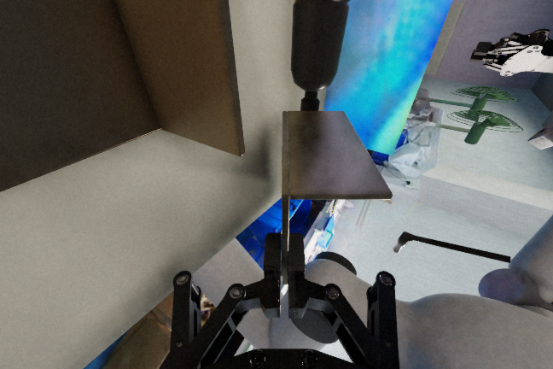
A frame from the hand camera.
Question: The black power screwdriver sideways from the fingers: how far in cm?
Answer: 1.7 cm to the right

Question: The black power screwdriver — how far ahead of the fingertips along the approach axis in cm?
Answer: approx. 7.6 cm

